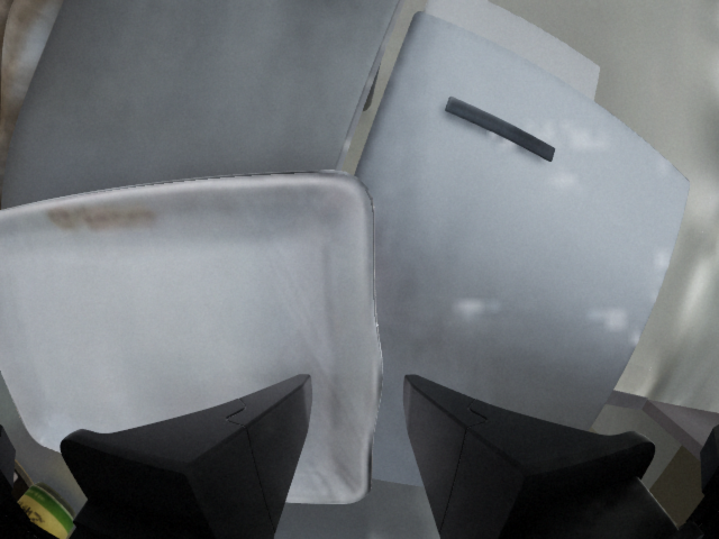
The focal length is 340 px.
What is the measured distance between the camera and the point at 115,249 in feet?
0.36

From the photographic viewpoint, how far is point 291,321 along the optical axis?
117 millimetres

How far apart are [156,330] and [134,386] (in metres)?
0.04

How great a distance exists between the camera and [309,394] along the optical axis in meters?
0.10

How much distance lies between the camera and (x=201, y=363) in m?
0.12

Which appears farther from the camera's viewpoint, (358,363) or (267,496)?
(358,363)

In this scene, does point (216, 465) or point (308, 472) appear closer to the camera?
point (216, 465)

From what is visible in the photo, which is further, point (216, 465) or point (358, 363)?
point (358, 363)

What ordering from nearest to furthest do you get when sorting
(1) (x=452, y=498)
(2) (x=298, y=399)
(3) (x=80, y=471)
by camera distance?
(3) (x=80, y=471)
(1) (x=452, y=498)
(2) (x=298, y=399)

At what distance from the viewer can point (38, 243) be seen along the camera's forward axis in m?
0.11

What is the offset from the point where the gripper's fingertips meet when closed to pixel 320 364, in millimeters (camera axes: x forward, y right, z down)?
(9, -13, -4)

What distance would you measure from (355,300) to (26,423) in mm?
212

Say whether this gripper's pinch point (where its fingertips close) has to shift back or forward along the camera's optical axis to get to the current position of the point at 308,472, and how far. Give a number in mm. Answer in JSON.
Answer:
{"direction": "forward", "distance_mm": 19}

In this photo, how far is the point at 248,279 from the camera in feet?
0.37

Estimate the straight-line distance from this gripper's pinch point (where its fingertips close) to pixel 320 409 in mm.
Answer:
25

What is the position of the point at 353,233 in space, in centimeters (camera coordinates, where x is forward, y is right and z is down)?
(10.2, -0.2, -1.1)

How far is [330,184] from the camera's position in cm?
9.7

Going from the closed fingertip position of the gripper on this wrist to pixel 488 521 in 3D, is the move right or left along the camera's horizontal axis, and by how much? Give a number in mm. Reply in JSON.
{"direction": "right", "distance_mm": 22}

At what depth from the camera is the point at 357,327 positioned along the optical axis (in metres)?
0.11

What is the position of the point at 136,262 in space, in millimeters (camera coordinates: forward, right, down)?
(110, -84, -3)

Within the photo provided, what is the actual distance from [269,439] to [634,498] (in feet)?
0.24

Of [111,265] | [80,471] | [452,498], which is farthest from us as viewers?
[111,265]

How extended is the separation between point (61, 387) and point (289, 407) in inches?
5.76

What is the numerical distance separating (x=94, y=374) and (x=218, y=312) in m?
0.08

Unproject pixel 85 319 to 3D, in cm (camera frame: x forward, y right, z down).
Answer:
(11.5, -11.9, 2.2)

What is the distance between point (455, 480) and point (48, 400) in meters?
0.21

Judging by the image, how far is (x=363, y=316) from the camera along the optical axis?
4.17 inches
